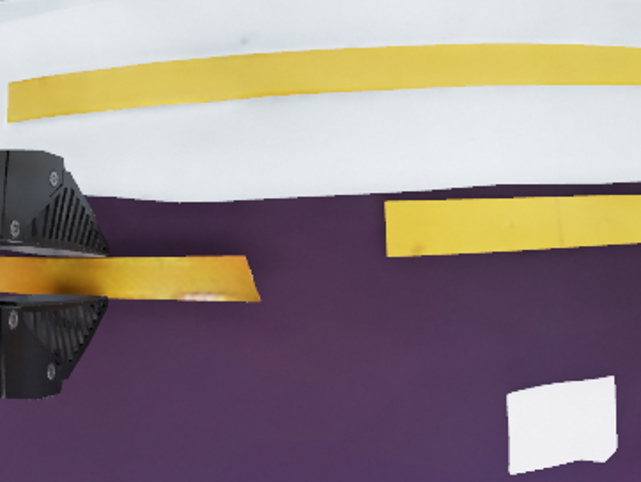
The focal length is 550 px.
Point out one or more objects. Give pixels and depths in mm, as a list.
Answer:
- long yellow strip [123, 93]: 255 mm

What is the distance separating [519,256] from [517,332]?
0.116 ft

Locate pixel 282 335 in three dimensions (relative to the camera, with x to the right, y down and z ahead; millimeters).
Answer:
(-17, 42, 240)

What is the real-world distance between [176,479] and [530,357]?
0.564ft

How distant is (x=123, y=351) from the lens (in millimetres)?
238

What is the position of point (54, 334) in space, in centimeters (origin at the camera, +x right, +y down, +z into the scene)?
(-8.1, 2.9, 15.3)

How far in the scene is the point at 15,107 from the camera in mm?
254

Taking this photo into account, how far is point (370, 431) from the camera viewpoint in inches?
9.20

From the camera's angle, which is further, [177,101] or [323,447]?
[177,101]

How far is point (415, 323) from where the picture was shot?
241 mm

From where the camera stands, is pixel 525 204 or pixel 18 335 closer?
pixel 18 335

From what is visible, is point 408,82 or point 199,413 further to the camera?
point 408,82

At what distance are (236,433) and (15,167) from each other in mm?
154

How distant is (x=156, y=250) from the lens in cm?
24.5

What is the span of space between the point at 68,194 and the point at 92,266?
0.044m

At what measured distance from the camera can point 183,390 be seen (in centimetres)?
23.6

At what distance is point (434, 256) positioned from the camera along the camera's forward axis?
246 millimetres

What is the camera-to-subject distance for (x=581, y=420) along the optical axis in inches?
9.19
